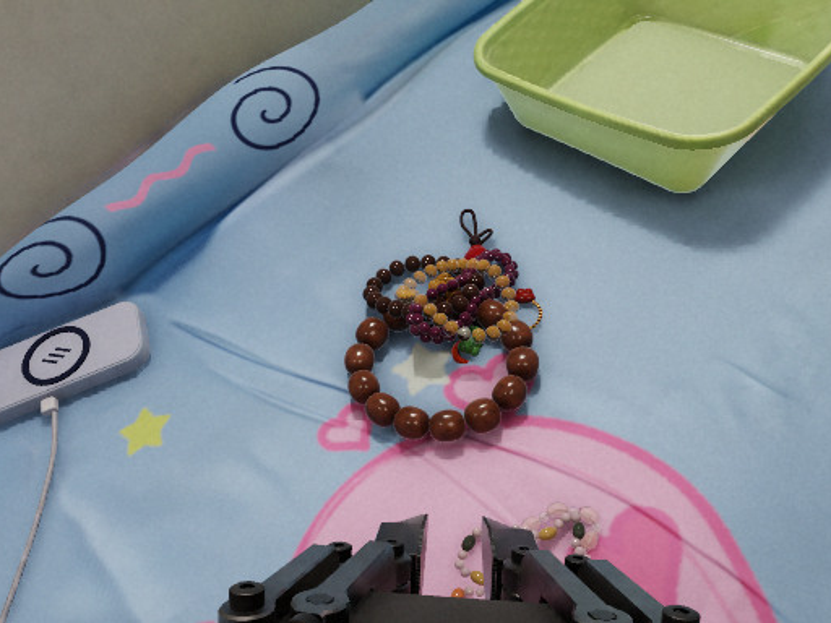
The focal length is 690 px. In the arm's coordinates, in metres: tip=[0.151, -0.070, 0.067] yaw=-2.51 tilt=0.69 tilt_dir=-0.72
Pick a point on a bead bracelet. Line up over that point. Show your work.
Bead bracelet: at (490, 333)
Spot straight below the gripper: (480, 588)
Gap right in the image ≈ 0.006 m
Gap up in the image ≈ 0.125 m
Image right, in the arm's axes = (cos(yaw), sin(yaw)) = (cos(-2.51), sin(-2.51)) = (-0.807, -0.590)
Image up, in the arm's axes = (-sin(yaw), cos(yaw)) = (0.590, -0.807)
Move = gap right × image right + gap up × image up = 0.006 × (-0.807, -0.590) + 0.125 × (0.590, -0.807) = (0.069, -0.104) m
New position = tip + move = (0.151, -0.070) + (0.069, -0.104) = (0.220, -0.174) m
Length of the move = √(0.069² + (-0.104)²) = 0.125 m
Lined up before the move (within 0.02 m)? 0.125 ≥ 0.02, so no
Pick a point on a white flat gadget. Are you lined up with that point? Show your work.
White flat gadget: at (109, 333)
Spot straight below the gripper: (480, 588)
Gap right in the image ≈ -0.225 m
Gap up in the image ≈ 0.150 m
Image right, in the arm's axes = (cos(yaw), sin(yaw)) = (cos(-2.51), sin(-2.51)) = (-0.807, -0.590)
Image up, in the arm's axes = (-sin(yaw), cos(yaw)) = (0.590, -0.807)
Move = gap right × image right + gap up × image up = -0.225 × (-0.807, -0.590) + 0.150 × (0.590, -0.807) = (0.270, 0.012) m
New position = tip + move = (0.151, -0.070) + (0.270, 0.012) = (0.421, -0.058) m
Length of the move = √(0.270² + 0.012²) = 0.270 m
Lined up (within 0.02 m)? 0.270 ≥ 0.02, so no
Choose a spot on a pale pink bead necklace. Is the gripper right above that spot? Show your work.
Pale pink bead necklace: at (589, 541)
Spot straight below the gripper: (480, 588)
Gap right in the image ≈ 0.048 m
Gap up in the image ≈ 0.020 m
Image right, in the arm's axes = (cos(yaw), sin(yaw)) = (cos(-2.51), sin(-2.51)) = (-0.807, -0.590)
Image up, in the arm's axes = (-sin(yaw), cos(yaw)) = (0.590, -0.807)
Move = gap right × image right + gap up × image up = 0.048 × (-0.807, -0.590) + 0.020 × (0.590, -0.807) = (-0.027, -0.044) m
New position = tip + move = (0.151, -0.070) + (-0.027, -0.044) = (0.124, -0.114) m
Length of the move = √((-0.027)² + (-0.044)²) = 0.052 m
Lined up (within 0.02 m)? 0.052 ≥ 0.02, so no
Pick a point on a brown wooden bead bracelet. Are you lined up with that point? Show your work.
Brown wooden bead bracelet: at (523, 362)
Spot straight below the gripper: (480, 588)
Gap right in the image ≈ 0.022 m
Gap up in the image ≈ 0.109 m
Image right, in the arm's axes = (cos(yaw), sin(yaw)) = (cos(-2.51), sin(-2.51)) = (-0.807, -0.590)
Image up, in the arm's axes = (-sin(yaw), cos(yaw)) = (0.590, -0.807)
Move = gap right × image right + gap up × image up = 0.022 × (-0.807, -0.590) + 0.109 × (0.590, -0.807) = (0.047, -0.101) m
New position = tip + move = (0.151, -0.070) + (0.047, -0.101) = (0.198, -0.171) m
Length of the move = √(0.047² + (-0.101)²) = 0.111 m
Lined up (within 0.02 m)? 0.111 ≥ 0.02, so no
